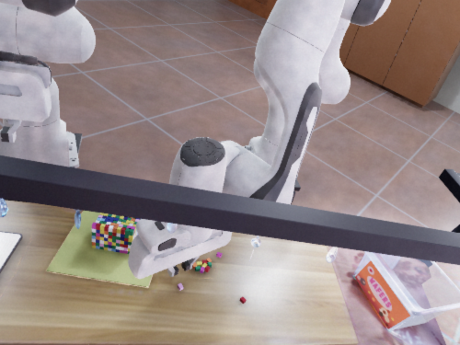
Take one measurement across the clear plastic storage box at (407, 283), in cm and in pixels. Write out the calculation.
Real size ~ 18.2 cm
Edge pixels: (373, 306), (437, 265)
Size in pixels = sqrt((437 - 373)**2 + (306 - 265)**2) = 76 px
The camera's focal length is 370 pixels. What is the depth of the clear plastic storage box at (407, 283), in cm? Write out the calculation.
Depth = focal length * real size / size in pixels = 370 * 18.2 / 76 = 88.6 cm
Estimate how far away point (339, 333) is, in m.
0.782
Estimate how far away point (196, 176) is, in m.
0.570
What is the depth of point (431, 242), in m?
0.488
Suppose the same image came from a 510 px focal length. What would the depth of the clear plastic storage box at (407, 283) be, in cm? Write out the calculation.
Depth = focal length * real size / size in pixels = 510 * 18.2 / 76 = 122.1 cm
